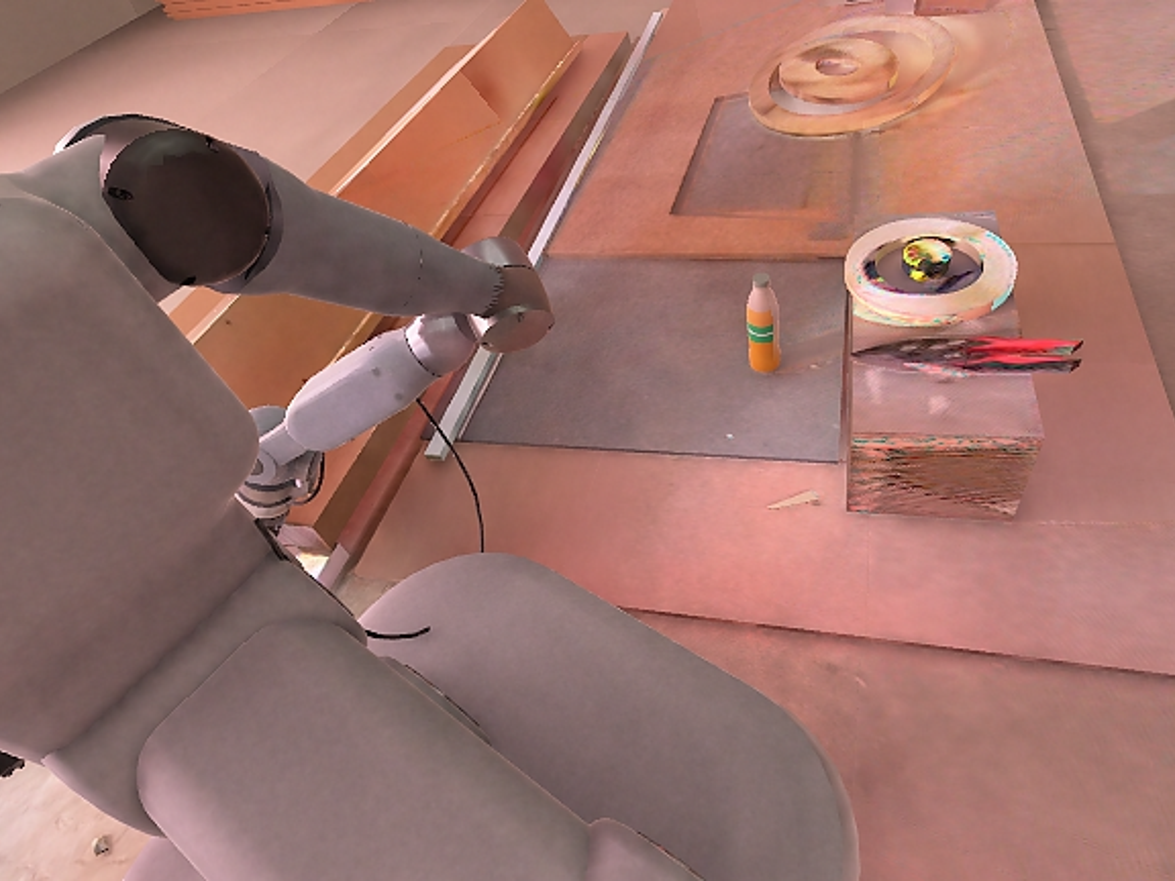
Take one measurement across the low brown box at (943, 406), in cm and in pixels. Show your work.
Real span ≈ 24.1 cm
Endpoints: (847, 406), (1038, 406)
Apparent span = 1038 − 847 = 191 px
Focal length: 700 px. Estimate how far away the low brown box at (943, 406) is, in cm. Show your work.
Depth = focal length × real span ÷ apparent span = 700 × 24.1 ÷ 191 = 88.3 cm
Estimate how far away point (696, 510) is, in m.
1.115
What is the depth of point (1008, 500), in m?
0.984
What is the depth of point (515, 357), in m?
1.419
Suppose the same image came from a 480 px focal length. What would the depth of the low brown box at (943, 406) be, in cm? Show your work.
Depth = focal length × real span ÷ apparent span = 480 × 24.1 ÷ 191 = 60.6 cm
